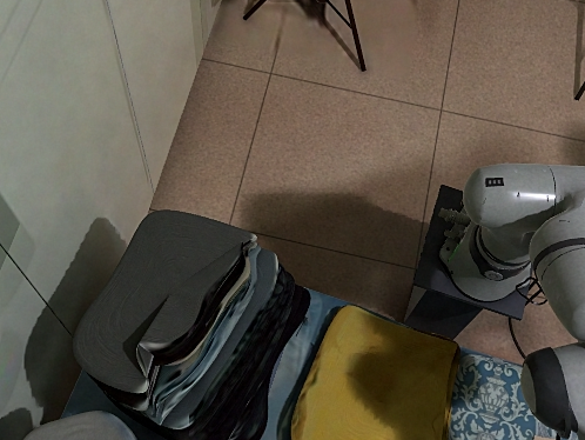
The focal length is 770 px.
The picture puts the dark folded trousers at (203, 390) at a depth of 1.22 m.
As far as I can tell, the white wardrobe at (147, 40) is 1.60 m from the camera.
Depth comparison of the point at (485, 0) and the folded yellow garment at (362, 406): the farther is the point at (485, 0).
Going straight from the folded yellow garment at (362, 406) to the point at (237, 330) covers 0.30 m.
